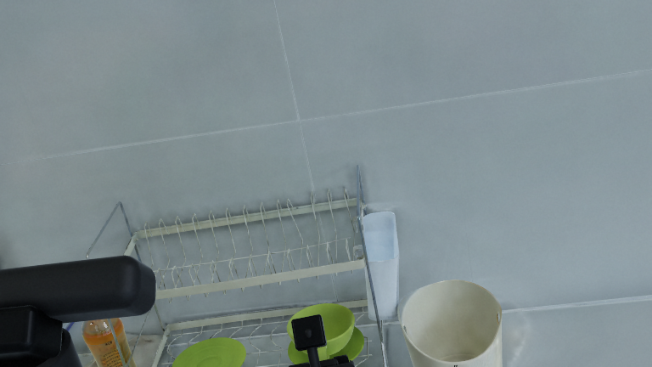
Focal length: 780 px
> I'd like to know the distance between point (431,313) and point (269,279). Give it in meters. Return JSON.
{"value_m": 0.286}
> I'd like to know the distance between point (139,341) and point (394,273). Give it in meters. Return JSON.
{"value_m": 0.545}
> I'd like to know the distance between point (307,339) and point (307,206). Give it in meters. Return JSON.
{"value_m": 0.308}
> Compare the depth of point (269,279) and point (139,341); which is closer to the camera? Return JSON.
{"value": "point (269,279)"}
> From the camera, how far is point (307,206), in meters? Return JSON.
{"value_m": 1.298}
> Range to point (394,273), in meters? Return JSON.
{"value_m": 1.153}
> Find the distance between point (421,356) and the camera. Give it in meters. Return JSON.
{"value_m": 1.136}
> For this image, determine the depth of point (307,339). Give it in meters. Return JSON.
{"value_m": 1.043}
